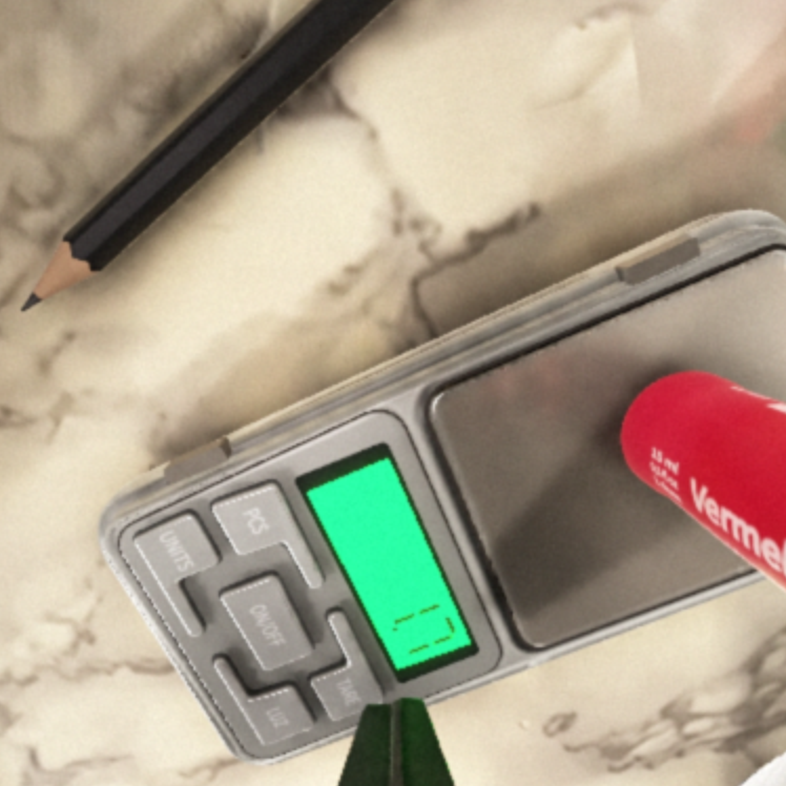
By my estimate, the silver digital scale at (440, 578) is 100 mm from the camera.
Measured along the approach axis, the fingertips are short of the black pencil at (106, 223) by 28 mm.
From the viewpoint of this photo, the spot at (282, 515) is 93 mm away.
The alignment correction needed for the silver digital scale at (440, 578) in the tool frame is 8 mm right and 18 mm up.
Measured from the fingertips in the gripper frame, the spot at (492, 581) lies 17 mm right, 17 mm up and 15 mm forward.
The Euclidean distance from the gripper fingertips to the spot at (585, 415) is 58 mm.
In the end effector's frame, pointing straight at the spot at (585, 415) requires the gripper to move up.
